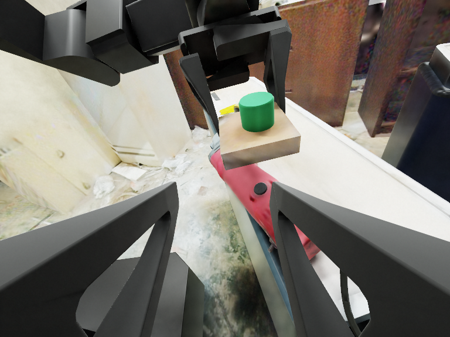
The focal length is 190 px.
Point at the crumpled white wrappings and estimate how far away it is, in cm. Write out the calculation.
Pixel: (166, 165)
Edges: (162, 168), (187, 155)
Size in pixels = sqrt((187 - 162)^2 + (168 - 155)^2) = 28 px
Actual size ≈ 23.4 cm
Depth = focal length * actual size / size in pixels = 190 * 23.4 / 28 = 158.8 cm
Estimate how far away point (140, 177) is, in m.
1.546
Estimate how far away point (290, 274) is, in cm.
6.8
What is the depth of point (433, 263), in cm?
2.6
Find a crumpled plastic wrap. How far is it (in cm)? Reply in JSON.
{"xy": [106, 182], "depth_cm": 153.5}
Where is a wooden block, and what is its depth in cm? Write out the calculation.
Pixel: (282, 133)
Edges: (219, 144), (294, 125)
Size in pixels = sqrt((294 - 219)^2 + (144 - 125)^2) = 77 px
Actual size ≈ 6.6 cm
Depth = focal length * actual size / size in pixels = 190 * 6.6 / 77 = 16.3 cm
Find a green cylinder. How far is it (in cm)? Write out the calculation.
Pixel: (255, 114)
Edges: (256, 91), (257, 132)
Size in pixels = sqrt((257 - 256)^2 + (132 - 91)^2) = 41 px
Actual size ≈ 3.6 cm
Depth = focal length * actual size / size in pixels = 190 * 3.6 / 41 = 16.7 cm
